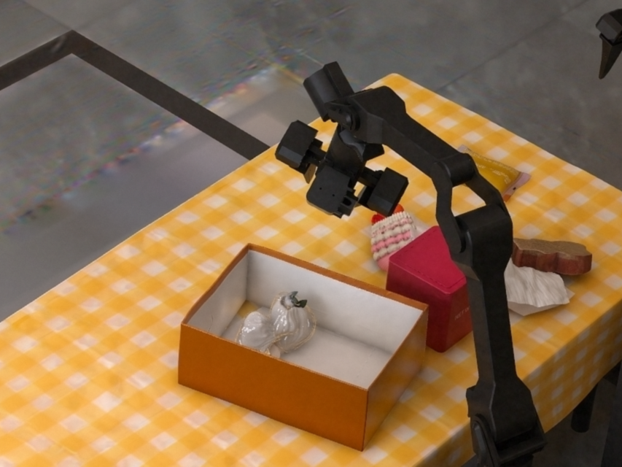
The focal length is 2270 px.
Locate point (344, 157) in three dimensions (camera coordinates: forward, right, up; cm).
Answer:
(311.6, 4.6, 10.3)

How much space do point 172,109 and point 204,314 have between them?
126.3 centimetres

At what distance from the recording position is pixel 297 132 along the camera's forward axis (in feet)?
10.48

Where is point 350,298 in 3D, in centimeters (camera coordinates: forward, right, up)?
(324.2, 5.6, -9.3)

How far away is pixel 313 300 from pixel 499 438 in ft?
1.40

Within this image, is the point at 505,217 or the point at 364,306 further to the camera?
the point at 364,306

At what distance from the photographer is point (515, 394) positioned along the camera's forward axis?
117.14 inches

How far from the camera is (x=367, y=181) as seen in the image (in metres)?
3.19

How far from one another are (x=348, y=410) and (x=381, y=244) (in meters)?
0.42

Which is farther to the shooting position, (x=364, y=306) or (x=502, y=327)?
(x=364, y=306)

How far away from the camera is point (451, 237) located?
2898mm

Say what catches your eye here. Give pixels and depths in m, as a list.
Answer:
- brown sponge (558, 256): 3.402 m
- orange box (378, 360): 3.252 m

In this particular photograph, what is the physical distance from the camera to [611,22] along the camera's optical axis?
3.38 metres

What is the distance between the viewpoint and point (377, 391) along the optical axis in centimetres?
307.3

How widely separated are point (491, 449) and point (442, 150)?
395 millimetres

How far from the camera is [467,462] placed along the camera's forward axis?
10.176 ft

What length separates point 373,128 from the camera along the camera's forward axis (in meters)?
3.01
